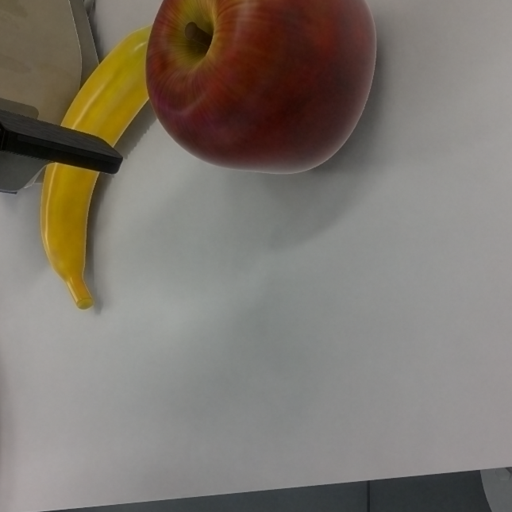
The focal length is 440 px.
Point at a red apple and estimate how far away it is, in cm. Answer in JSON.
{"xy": [266, 40], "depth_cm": 12.9}
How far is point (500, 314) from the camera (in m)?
0.143
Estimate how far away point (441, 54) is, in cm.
15.6
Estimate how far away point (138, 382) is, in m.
0.299
